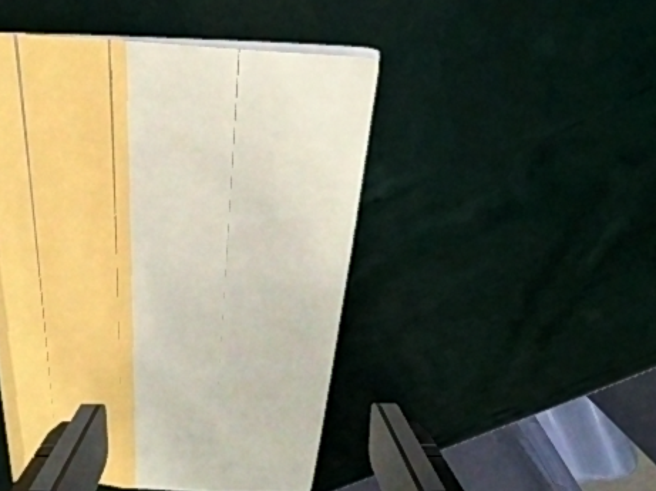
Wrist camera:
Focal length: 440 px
Taking depth into account, point (635, 356) and the notebook near (187, 158) are 22 cm apart.
Seen from the camera, of point (226, 457) and the notebook near (187, 158) the further one is point (226, 457).
Seen from the camera, point (328, 73) lies at a depth of 16 cm.
Between point (578, 366) and point (582, 88), the one more in the foreground is point (582, 88).
From point (26, 229) to point (328, 73) it is 13 cm.
Between point (578, 366) and point (120, 4), the distance is 25 cm.
The distance separating point (226, 457) and point (582, 88) is roughly 22 cm.
